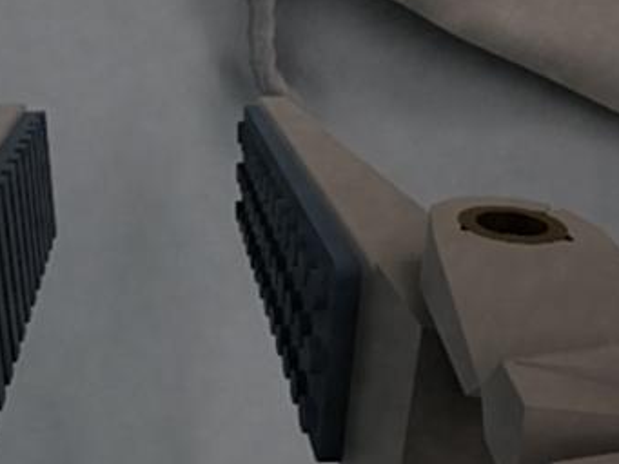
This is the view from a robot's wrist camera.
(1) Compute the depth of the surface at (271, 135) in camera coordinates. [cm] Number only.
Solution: 8.6
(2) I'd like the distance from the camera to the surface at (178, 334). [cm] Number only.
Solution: 20.1
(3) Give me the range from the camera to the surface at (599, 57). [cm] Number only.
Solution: 15.6
